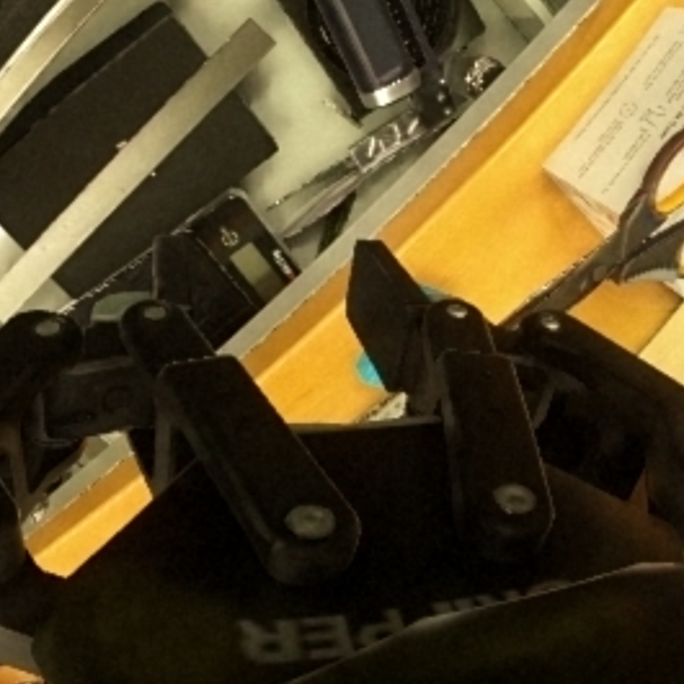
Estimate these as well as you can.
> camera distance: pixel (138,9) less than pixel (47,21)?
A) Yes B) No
B
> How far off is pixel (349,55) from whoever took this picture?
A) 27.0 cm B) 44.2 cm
B
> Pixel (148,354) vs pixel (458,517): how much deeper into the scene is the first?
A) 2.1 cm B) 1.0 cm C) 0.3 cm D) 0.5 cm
A
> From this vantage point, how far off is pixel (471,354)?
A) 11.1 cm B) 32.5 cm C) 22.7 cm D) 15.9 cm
A
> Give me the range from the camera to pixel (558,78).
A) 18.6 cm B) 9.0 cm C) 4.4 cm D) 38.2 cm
D
